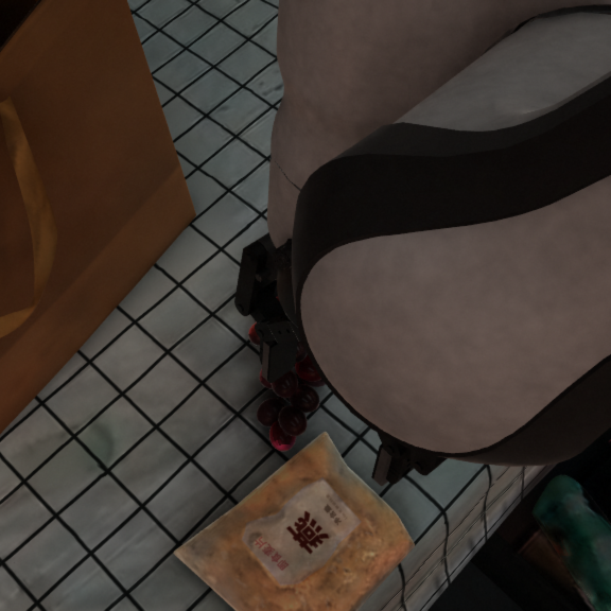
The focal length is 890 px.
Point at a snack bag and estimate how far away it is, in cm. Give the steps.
Location: (250, 558)
Edge pixels: (232, 607), (375, 493)
Size in pixels = sqrt((375 - 232)^2 + (607 - 493)^2) = 183 px
True size ≈ 12.1 cm
Distance = focal length * true size / size in pixels = 890 * 12.1 / 183 = 58.8 cm
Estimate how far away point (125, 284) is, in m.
0.717
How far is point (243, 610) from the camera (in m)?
0.576
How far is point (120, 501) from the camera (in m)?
0.638
